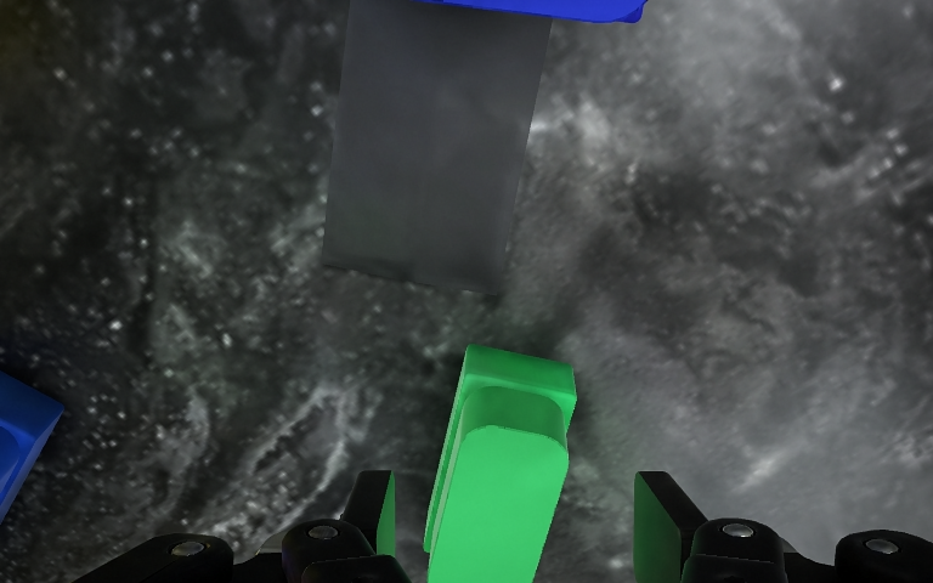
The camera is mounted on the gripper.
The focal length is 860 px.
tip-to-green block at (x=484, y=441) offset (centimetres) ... left: 0.5, up: 0.4 and forward: 4.2
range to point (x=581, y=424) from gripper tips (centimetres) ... 8.7
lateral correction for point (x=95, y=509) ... left
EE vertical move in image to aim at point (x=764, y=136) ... up
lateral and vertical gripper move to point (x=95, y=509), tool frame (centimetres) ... left: 13.0 and down: 3.3
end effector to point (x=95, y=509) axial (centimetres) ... 10.3
